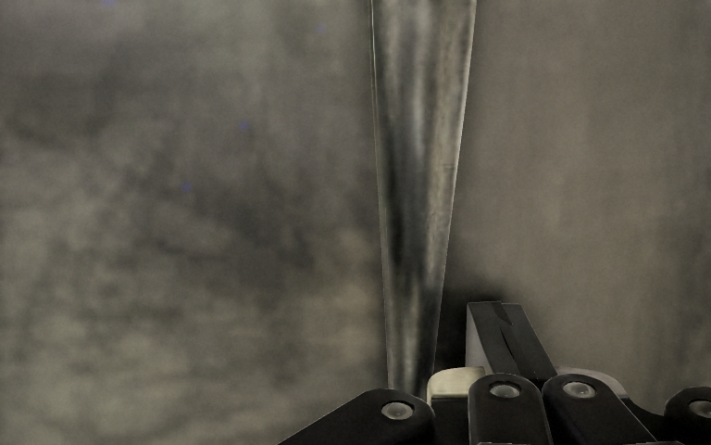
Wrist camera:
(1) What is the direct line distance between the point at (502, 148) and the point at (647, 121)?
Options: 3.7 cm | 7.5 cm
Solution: 3.7 cm
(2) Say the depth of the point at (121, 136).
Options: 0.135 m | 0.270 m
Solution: 0.135 m
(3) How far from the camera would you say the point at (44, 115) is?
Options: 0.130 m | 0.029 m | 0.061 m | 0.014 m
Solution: 0.130 m
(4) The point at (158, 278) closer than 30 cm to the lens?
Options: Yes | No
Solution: Yes
